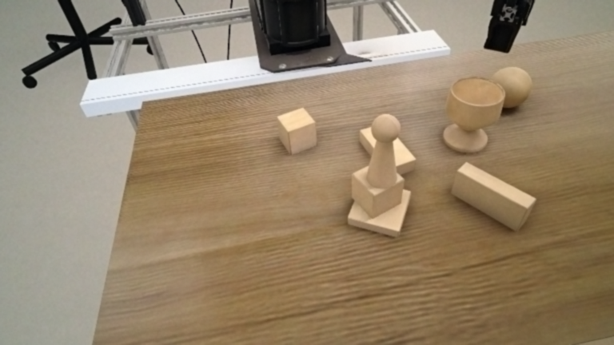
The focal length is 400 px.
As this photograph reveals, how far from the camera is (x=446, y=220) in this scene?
0.334 m

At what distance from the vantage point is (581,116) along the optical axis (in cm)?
41.5

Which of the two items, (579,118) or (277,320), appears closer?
(277,320)

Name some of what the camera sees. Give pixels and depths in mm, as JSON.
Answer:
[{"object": "flat square wooden block", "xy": [385, 220], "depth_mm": 327}, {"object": "rectangular wooden block", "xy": [496, 206], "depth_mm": 322}, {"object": "wooden cube", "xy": [361, 190], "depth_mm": 323}, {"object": "wooden goblet", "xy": [480, 109], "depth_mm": 348}]

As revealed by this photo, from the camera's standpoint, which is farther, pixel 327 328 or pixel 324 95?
pixel 324 95

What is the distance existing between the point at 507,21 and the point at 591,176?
158 millimetres

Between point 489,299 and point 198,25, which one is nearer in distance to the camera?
point 489,299

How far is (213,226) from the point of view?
34.7 centimetres

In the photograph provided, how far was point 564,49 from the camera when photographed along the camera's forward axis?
0.506m

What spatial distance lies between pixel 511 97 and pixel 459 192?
13.6cm

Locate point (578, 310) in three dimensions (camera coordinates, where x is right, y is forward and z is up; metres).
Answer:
(0.185, 0.273, -0.094)

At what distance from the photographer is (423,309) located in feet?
0.924

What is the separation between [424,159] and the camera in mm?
387

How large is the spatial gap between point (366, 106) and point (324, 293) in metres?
0.233

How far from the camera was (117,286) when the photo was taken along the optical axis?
0.312 metres

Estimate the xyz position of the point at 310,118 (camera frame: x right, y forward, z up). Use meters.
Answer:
(0.004, 0.396, 0.053)

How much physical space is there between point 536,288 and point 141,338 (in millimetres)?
281

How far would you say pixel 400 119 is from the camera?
0.432 metres
